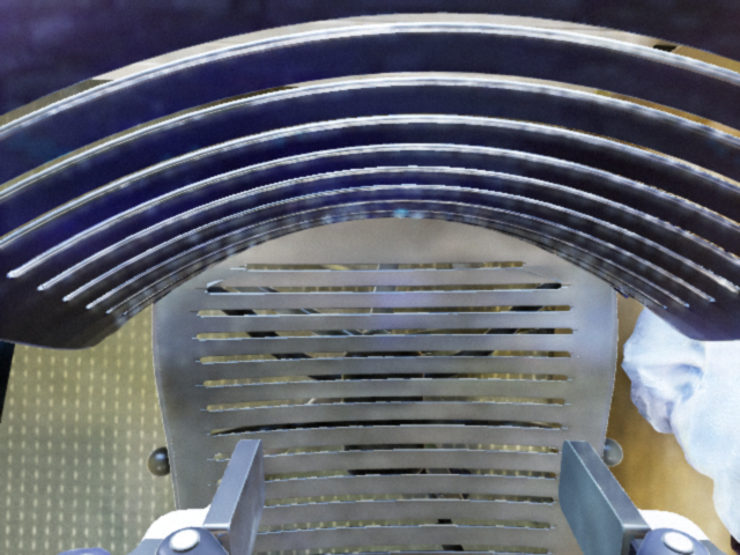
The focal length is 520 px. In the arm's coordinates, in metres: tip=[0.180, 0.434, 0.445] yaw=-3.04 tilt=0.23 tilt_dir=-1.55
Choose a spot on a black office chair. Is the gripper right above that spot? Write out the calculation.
Black office chair: pixel (464, 185)
Where the gripper would land: (374, 322)
Error right in the image ≈ 0.043 m
Error up in the image ≈ 0.104 m
Image right, in the arm's axes = (cos(yaw), sin(yaw)) = (cos(-3.04), sin(-3.04)) = (-0.995, -0.101)
Image up, in the arm's axes = (-sin(yaw), cos(yaw)) = (0.101, -0.995)
Move = error right * image right + error up * image up = 0.043 * (-0.995, -0.101) + 0.104 * (0.101, -0.995) = (-0.032, -0.108) m
Goal = tip + move = (0.180, 0.434) + (-0.032, -0.108) = (0.148, 0.326) m
Length of the move = sqrt((-0.032)^2 + (-0.108)^2) = 0.113 m
Lined up (within 0.02 m)? 0.113 >= 0.02, so no
